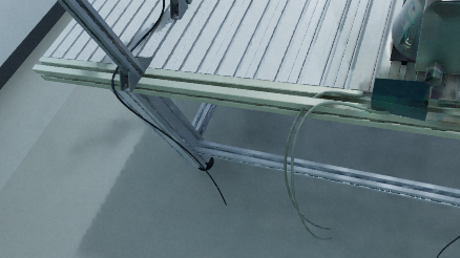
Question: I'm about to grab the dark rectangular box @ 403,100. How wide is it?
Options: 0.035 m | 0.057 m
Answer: 0.057 m

